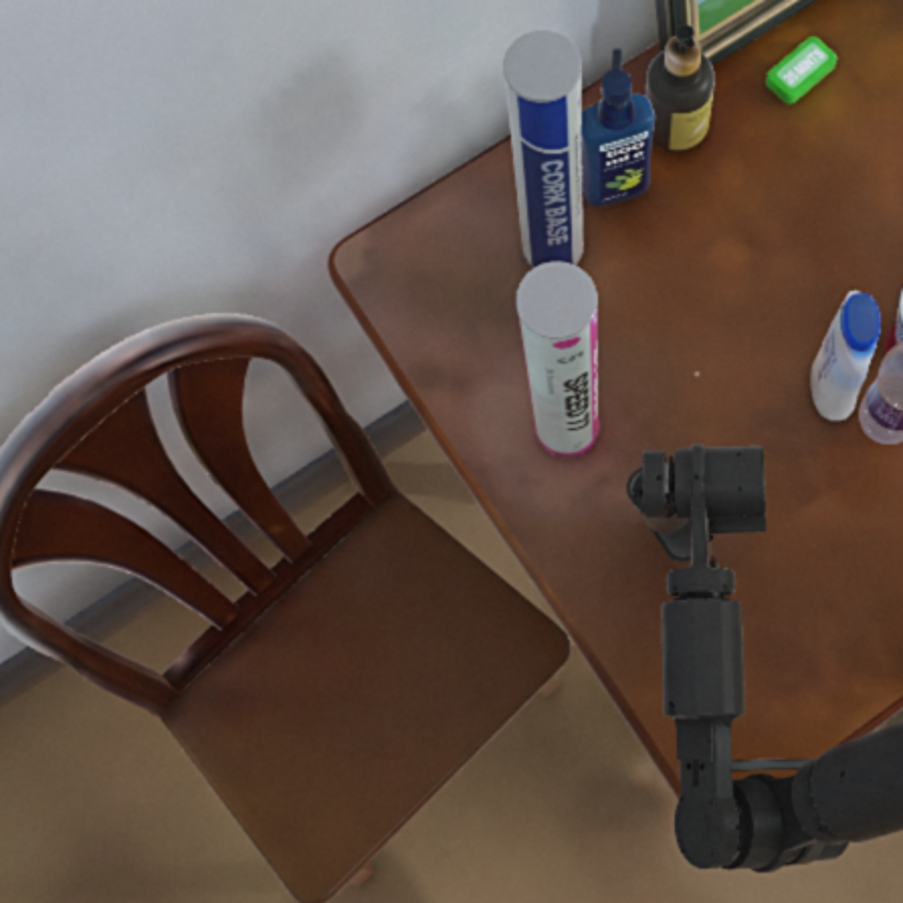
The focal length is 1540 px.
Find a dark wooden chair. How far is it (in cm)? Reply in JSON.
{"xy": [297, 754], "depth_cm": 192.0}
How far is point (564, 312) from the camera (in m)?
1.307
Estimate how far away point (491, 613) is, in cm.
197.2
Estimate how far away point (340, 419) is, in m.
1.789
